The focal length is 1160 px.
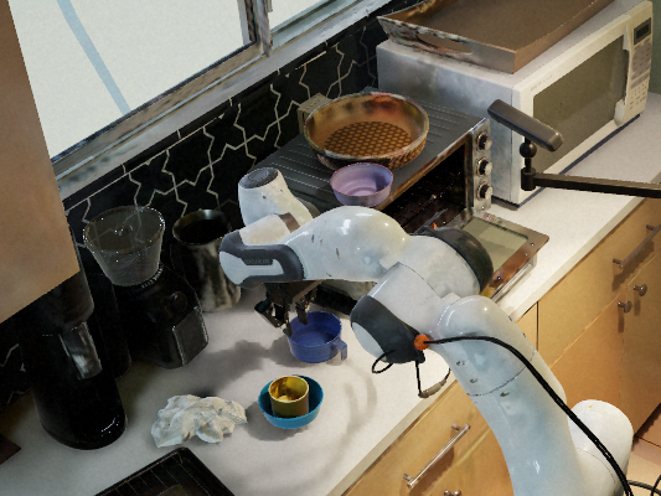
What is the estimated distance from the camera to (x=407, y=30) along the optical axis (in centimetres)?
254.4

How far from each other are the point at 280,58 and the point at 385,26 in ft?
0.807

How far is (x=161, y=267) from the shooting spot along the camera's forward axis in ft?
7.316

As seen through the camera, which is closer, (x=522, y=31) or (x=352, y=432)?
(x=352, y=432)

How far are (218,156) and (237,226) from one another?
7.44 inches

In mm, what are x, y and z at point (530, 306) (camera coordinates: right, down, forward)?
(401, 118, 2343)

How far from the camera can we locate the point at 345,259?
63.73 inches

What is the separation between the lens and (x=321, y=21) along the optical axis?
2664 mm

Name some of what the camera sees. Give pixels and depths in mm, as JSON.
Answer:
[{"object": "coffee grinder", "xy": [118, 232], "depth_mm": 2164}, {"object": "light purple bowl", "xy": [349, 192], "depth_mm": 2206}, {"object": "brown-orange bowl", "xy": [394, 138], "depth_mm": 2353}]

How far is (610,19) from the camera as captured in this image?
2.621 metres

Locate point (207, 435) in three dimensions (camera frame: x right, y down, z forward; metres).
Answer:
(-0.217, 0.332, 2.049)

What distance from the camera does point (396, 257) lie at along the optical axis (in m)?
1.601

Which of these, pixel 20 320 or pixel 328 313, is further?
pixel 328 313

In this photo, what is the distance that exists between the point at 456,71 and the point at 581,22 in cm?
32.9

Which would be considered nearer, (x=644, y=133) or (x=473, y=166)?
(x=473, y=166)

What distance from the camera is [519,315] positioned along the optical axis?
2.316m

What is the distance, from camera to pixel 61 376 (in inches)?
80.49

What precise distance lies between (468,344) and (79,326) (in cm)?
76.2
